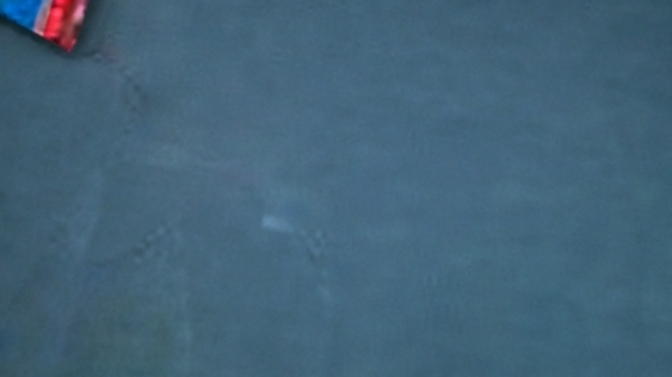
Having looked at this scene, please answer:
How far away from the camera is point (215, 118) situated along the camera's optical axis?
48.0 cm

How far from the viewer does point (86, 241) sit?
463mm

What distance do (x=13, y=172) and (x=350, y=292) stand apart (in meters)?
0.163

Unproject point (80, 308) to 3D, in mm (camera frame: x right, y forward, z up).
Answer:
(-113, 455, -53)

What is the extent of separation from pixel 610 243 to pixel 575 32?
106 mm

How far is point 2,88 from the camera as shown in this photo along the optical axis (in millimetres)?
479

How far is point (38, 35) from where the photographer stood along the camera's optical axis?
0.486 m

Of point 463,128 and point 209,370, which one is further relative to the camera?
point 463,128

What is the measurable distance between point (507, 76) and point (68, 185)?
0.213 meters

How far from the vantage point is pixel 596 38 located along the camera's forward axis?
501mm

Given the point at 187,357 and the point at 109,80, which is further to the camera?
the point at 109,80

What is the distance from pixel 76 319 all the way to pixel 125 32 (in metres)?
0.137

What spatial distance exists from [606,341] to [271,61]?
0.669 ft

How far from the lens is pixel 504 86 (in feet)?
1.613

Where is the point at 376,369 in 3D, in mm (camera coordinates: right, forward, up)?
(18, 455, -81)

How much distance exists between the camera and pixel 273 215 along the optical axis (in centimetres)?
47.0

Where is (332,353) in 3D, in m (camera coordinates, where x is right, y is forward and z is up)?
(-0.002, 0.456, -0.074)

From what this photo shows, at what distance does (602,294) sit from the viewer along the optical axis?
1.537 feet

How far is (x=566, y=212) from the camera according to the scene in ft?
1.567

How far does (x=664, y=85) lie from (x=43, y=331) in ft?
1.028
